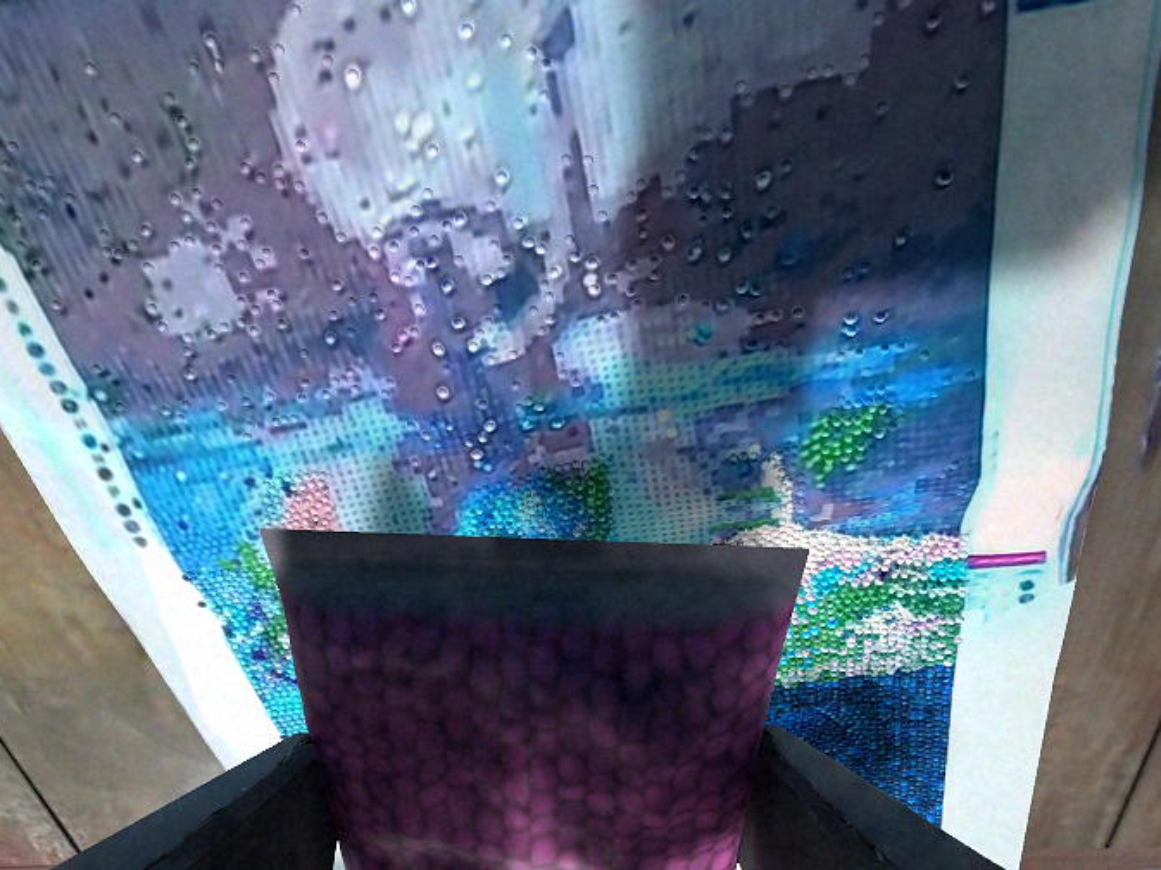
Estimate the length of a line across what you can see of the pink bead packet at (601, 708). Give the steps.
True span ~ 4.0 cm
Endpoints: (302, 698), (765, 715)
Span in pixels = sqrt((765 - 302)**2 + (715 - 698)**2) = 463 px
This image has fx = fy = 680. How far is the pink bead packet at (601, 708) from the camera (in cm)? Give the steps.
Depth = focal length * true span / span in pixels = 680 * 4.0 / 463 = 5.9 cm
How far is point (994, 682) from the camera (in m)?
0.221
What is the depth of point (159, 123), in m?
0.152
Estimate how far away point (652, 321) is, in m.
0.169
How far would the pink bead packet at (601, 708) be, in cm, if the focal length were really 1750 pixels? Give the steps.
Depth = focal length * true span / span in pixels = 1750 * 4.0 / 463 = 15.1 cm
